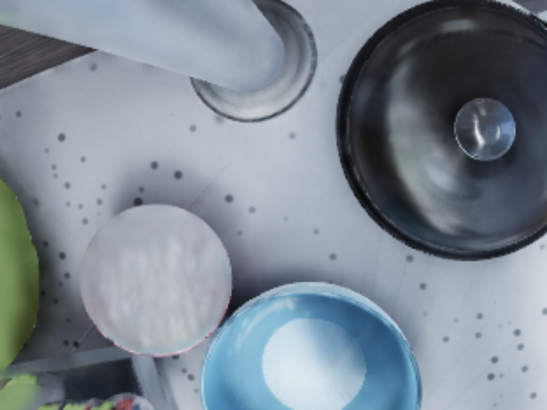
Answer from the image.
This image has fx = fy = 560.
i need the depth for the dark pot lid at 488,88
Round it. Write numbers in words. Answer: seventeen centimetres
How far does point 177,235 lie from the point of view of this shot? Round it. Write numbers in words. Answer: eighteen centimetres
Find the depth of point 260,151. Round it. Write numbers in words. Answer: twenty centimetres
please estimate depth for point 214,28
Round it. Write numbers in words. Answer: ten centimetres
